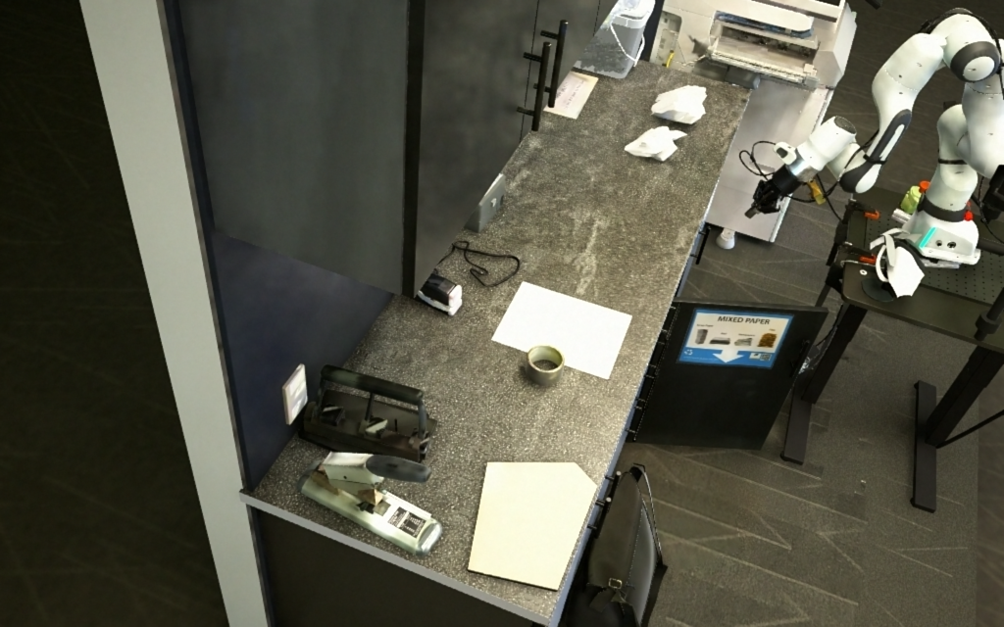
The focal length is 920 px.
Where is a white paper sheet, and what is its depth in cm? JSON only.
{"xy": [591, 353], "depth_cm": 215.1}
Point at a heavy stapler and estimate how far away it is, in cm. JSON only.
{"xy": [353, 483], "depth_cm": 173.1}
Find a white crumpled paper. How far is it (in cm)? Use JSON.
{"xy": [693, 96], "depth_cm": 286.4}
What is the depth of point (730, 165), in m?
3.660
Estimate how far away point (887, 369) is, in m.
3.422
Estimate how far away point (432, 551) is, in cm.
175.0
